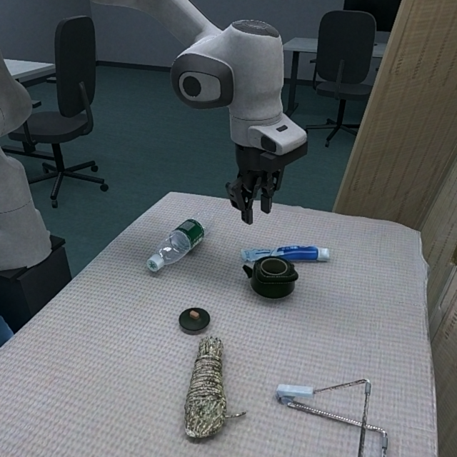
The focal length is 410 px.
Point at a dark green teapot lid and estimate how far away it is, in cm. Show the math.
Location: (196, 320)
Opposite edges: (178, 319), (210, 319)
Size in the image = 210 - 178 = 32 px
Actual size: about 6.2 cm
Depth = focal length * actual size / size in the image = 410 * 6.2 / 32 = 79.4 cm
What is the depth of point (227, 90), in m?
0.620
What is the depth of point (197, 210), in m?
1.172
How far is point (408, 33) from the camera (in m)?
1.124
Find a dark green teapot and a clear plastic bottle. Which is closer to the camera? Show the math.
Dark green teapot: at (265, 273), depth: about 84.4 cm
Clear plastic bottle: at (205, 223), depth: about 101.8 cm
Compare the depths: 84.4 < 101.8
Closer: dark green teapot
